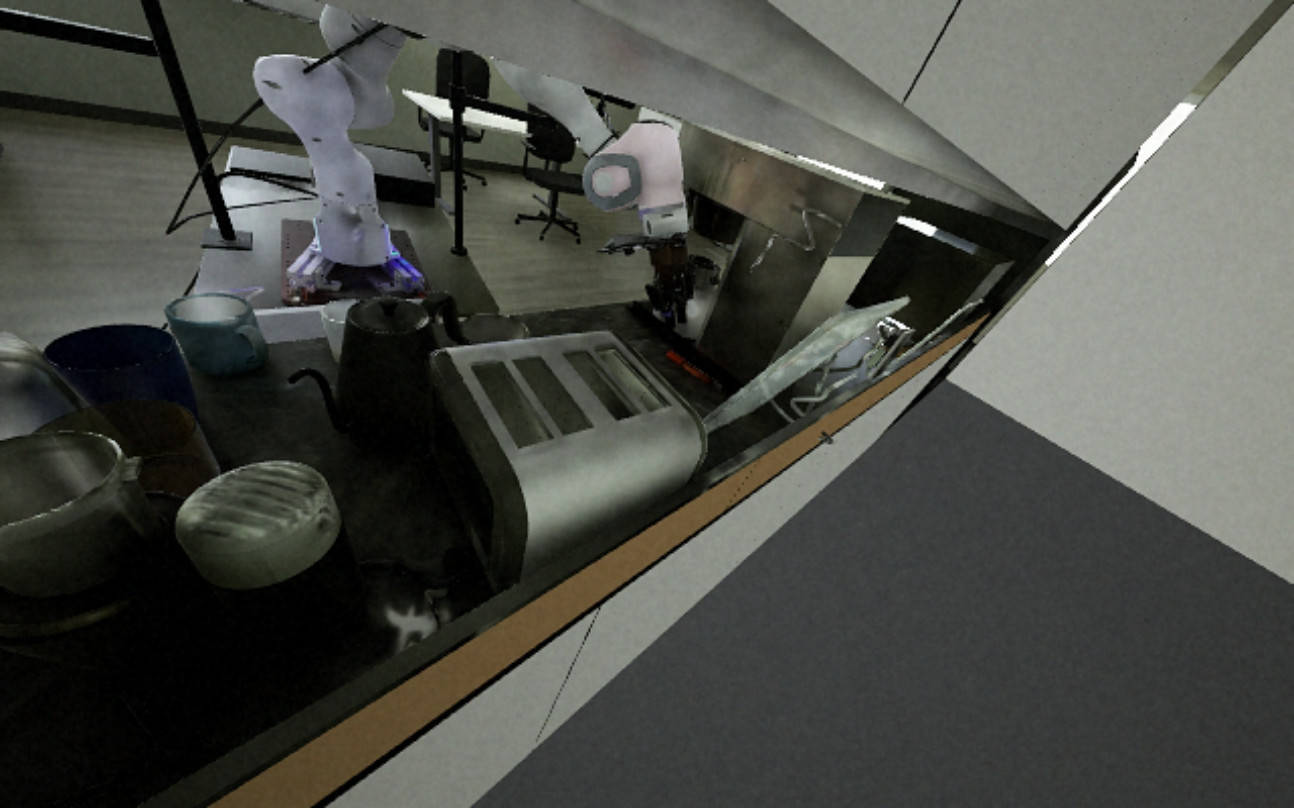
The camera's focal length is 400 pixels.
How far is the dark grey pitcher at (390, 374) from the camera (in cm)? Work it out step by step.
Physical span ≈ 23.8 cm
Endpoints: (335, 430), (456, 309)
Span in the image = √((456 − 335)² + (430 − 309)²) = 171 px
Distance from the camera = focal length × physical span ÷ span in the image = 400 × 23.8 ÷ 171 = 55.7 cm
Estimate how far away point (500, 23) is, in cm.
31.4
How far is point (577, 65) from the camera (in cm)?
36.8
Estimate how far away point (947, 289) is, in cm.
144.0
